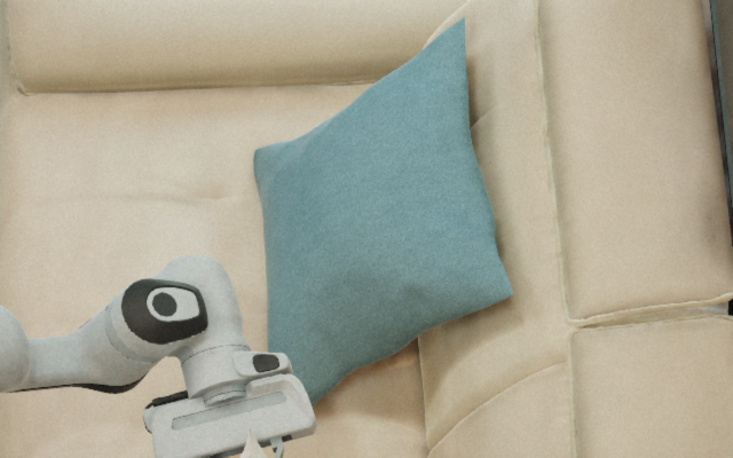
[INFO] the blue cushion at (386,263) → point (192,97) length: 0.56 metres.
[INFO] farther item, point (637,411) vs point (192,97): Point (192,97).
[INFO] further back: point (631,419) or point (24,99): Point (24,99).
